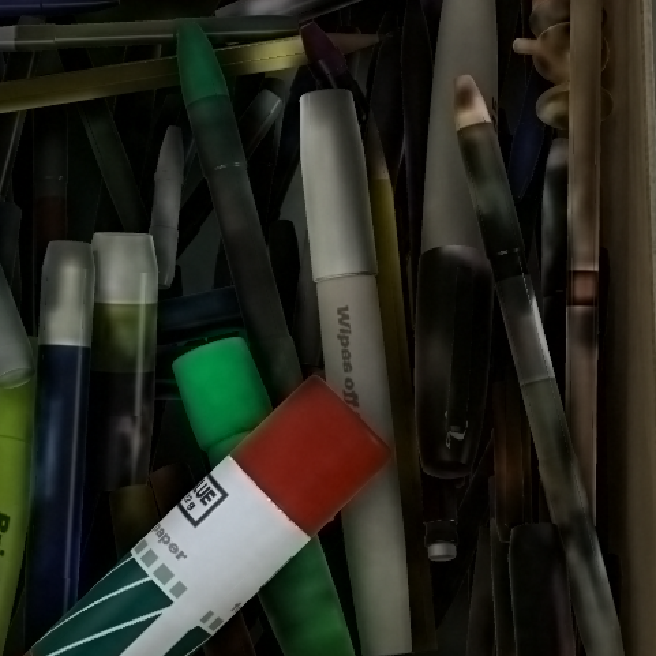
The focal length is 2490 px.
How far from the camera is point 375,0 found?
2.126ft

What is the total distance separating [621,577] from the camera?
56.3 cm

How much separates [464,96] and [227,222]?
6.5cm

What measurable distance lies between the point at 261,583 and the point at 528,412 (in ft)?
0.23

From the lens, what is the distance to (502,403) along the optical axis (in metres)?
0.56

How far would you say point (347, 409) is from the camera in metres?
0.54

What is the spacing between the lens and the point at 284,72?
645 mm

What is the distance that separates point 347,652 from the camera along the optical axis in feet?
1.84

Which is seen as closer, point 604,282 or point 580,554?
point 580,554

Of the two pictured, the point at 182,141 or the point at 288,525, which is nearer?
the point at 288,525

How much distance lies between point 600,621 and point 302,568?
0.07m

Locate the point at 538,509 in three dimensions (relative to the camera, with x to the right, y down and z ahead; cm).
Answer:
(4.9, 4.2, 58.1)

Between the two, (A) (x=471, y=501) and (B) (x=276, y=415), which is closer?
(B) (x=276, y=415)

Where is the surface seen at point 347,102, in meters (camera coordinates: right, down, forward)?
(0.004, -0.052, 0.580)

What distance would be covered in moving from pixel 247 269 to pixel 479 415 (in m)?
0.07

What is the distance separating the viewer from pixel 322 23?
2.056ft

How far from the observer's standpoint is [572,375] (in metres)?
0.56
